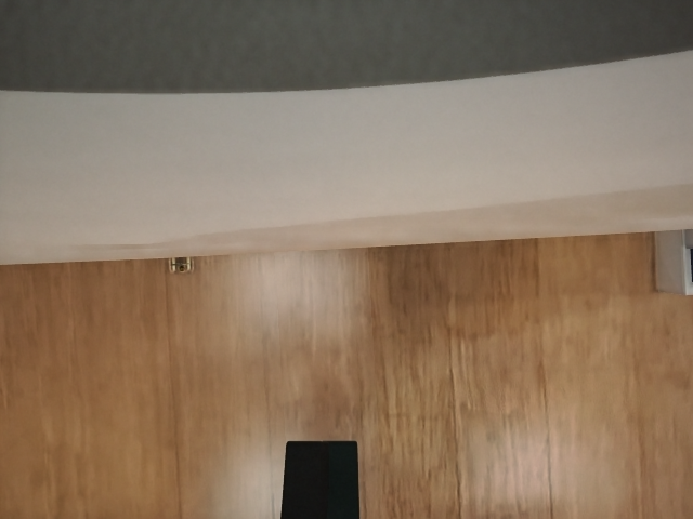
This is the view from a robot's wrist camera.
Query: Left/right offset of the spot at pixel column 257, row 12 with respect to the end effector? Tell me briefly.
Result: Looks like 0.4 inches to the left.
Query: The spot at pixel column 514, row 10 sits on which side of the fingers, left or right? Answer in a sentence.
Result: That's right.
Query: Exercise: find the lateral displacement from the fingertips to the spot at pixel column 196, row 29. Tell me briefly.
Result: About 0.9 inches to the left.
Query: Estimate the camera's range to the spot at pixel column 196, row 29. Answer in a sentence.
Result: It's 4.8 inches away.
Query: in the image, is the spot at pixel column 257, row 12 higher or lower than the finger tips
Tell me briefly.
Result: The spot at pixel column 257, row 12 is higher in the image.
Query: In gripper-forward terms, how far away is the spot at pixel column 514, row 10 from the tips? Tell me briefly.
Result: Roughly 2.0 inches ahead of the tips.
